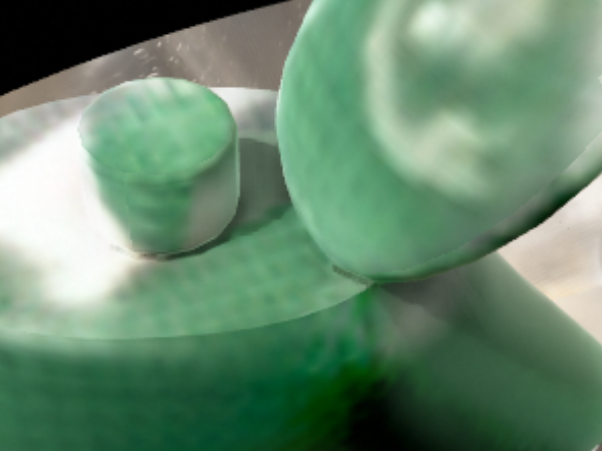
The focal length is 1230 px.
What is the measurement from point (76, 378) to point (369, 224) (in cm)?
2.2

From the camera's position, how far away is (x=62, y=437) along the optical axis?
0.083 metres

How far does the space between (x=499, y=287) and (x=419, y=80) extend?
2.6 cm

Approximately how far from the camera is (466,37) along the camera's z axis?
0.075 meters

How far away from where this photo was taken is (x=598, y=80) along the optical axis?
0.070m

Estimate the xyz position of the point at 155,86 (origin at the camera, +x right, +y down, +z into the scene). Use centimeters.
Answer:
(-1.0, -1.0, 8.7)

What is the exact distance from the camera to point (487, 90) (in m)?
0.074

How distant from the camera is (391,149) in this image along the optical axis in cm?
7.8

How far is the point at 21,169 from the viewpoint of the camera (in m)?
0.093

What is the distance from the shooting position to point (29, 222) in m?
0.089

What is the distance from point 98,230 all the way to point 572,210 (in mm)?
546

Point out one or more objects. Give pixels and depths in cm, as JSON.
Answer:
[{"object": "cream cleaner bottle", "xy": [261, 370], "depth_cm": 8.1}]

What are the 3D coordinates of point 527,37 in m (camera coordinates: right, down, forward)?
(0.013, -0.011, 0.072)

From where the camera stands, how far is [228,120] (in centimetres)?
8.5
